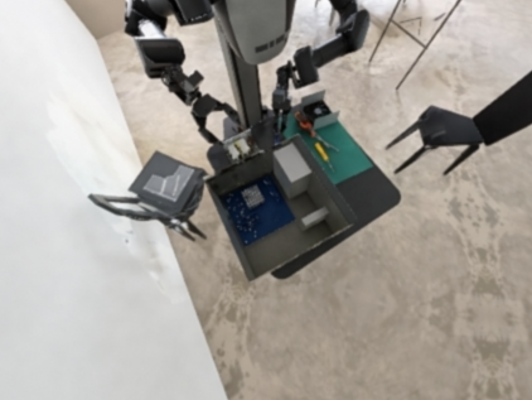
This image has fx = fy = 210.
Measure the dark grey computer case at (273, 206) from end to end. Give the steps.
Physical size ~ 44.0 cm
Edge pixels: (226, 230), (330, 178)
Size in pixels = sqrt((330 - 226)**2 + (230 - 178)**2) = 116 px
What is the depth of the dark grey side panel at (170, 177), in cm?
134.7
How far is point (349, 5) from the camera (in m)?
0.801
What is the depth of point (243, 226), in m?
0.906
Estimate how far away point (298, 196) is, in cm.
96.5
